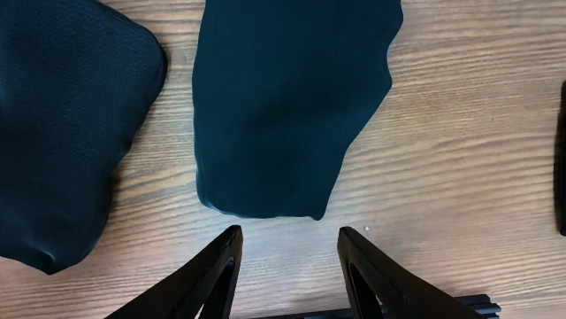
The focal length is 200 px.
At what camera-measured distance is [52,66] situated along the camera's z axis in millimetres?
144

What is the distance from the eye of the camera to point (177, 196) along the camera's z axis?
0.211 m

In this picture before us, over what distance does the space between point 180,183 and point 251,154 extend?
9.5 centimetres

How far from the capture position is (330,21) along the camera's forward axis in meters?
0.154

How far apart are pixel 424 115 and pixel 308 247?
0.184 meters

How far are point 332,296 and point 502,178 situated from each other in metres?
0.231

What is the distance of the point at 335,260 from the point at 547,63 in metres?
0.283

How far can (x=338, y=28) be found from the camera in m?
0.155

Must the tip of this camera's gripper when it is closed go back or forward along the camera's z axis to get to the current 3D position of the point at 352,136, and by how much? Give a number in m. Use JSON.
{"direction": "forward", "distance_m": 0.087}

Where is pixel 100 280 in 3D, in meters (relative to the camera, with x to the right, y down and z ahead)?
(-0.212, 0.140, 0.234)

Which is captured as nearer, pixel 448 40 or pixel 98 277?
pixel 448 40

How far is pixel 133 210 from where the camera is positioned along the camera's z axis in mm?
214

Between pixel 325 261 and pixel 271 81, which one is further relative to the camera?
pixel 325 261

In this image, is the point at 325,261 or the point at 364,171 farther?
the point at 325,261

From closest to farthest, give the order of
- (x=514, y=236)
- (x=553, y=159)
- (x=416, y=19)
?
1. (x=416, y=19)
2. (x=553, y=159)
3. (x=514, y=236)

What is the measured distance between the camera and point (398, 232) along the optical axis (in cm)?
23.0

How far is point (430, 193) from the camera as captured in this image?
219 mm

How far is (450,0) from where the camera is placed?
0.174m

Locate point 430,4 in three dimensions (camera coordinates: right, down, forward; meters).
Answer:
(0.127, -0.133, 0.175)

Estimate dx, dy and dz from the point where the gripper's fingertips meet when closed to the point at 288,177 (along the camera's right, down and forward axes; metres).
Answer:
(0.002, -0.021, 0.082)

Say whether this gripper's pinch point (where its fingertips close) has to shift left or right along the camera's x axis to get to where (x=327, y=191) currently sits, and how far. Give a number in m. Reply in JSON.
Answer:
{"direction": "right", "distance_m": 0.040}

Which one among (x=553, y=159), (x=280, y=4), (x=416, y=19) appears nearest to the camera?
(x=280, y=4)

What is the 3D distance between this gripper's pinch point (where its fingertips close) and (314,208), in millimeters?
103

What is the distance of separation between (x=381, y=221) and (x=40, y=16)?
1.092 ft

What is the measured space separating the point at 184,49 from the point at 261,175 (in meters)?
0.129

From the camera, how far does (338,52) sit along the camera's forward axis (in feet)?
0.517

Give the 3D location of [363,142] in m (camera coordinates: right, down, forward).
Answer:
(0.081, -0.017, 0.203)
